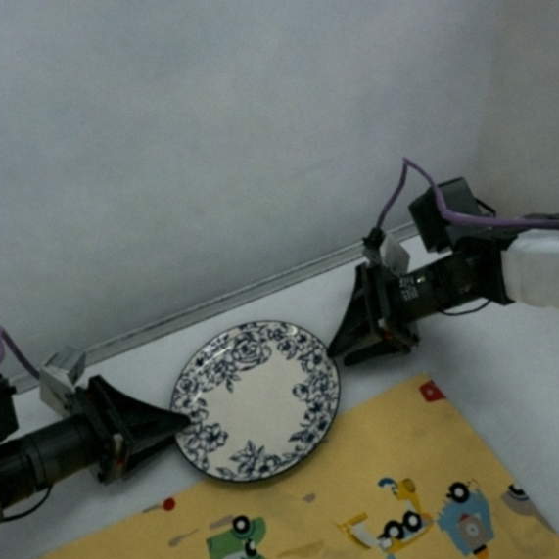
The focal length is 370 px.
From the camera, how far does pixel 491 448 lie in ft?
1.249

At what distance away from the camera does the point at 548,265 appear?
0.251 meters

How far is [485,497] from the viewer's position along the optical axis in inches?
13.79

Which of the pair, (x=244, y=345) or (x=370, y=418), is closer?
(x=370, y=418)

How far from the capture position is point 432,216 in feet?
1.297

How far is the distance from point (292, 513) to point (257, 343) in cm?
22.0

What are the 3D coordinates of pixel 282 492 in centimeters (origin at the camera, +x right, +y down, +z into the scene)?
(0.4, 23.0, 38.9)

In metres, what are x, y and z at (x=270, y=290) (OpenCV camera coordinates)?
(-0.014, 0.020, 0.632)

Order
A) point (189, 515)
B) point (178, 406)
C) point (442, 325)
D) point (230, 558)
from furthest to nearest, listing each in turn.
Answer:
1. point (442, 325)
2. point (178, 406)
3. point (189, 515)
4. point (230, 558)

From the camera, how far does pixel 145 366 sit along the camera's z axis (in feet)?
1.803

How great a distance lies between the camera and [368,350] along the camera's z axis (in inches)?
18.32

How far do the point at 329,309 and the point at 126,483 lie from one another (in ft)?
1.130

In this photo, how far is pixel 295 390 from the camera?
0.467 meters

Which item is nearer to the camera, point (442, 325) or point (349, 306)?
point (349, 306)

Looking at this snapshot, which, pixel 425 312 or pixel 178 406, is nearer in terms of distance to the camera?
pixel 425 312

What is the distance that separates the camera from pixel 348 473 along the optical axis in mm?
390

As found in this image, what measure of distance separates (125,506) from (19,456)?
13.6 cm

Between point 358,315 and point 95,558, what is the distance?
0.385 metres

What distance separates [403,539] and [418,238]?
0.451 metres

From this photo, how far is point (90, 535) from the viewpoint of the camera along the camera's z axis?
39.7 cm

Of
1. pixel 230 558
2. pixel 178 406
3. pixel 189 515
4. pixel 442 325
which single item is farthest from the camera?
pixel 442 325

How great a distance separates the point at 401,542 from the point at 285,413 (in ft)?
0.575

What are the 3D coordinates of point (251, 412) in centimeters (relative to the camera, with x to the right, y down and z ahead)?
(-3.5, 16.7, 45.7)
